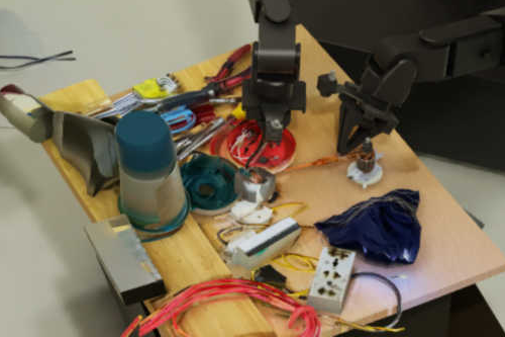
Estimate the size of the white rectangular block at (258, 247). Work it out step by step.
Actual span ≈ 12.2 cm
Edges: (232, 265), (297, 221)
Apparent span = √((297 − 232)² + (265 − 221)²) = 78 px
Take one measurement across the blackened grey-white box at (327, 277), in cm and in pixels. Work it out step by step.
Actual span ≈ 5.3 cm
Edges: (314, 274), (348, 283)
Apparent span = √((348 − 314)² + (283 − 274)²) = 35 px
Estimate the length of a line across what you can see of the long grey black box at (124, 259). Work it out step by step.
Actual span ≈ 7.1 cm
Edges: (105, 271), (144, 249)
Apparent span = √((144 − 105)² + (271 − 249)²) = 45 px
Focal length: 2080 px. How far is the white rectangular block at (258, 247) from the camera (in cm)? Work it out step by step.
Distance = focal length × actual span ÷ apparent span = 2080 × 12.2 ÷ 78 = 325.3 cm
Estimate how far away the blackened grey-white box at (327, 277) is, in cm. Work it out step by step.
Distance = focal length × actual span ÷ apparent span = 2080 × 5.3 ÷ 35 = 315.0 cm
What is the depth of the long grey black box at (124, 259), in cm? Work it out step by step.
Distance = focal length × actual span ÷ apparent span = 2080 × 7.1 ÷ 45 = 328.2 cm
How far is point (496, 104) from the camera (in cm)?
371.5
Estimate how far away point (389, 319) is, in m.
3.226
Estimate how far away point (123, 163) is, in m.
3.158
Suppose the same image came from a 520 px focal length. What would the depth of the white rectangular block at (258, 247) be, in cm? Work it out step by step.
Distance = focal length × actual span ÷ apparent span = 520 × 12.2 ÷ 78 = 81.3 cm
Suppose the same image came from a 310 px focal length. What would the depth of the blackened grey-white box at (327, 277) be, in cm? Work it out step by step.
Distance = focal length × actual span ÷ apparent span = 310 × 5.3 ÷ 35 = 46.9 cm
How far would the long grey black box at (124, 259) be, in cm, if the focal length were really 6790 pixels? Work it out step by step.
Distance = focal length × actual span ÷ apparent span = 6790 × 7.1 ÷ 45 = 1071.3 cm
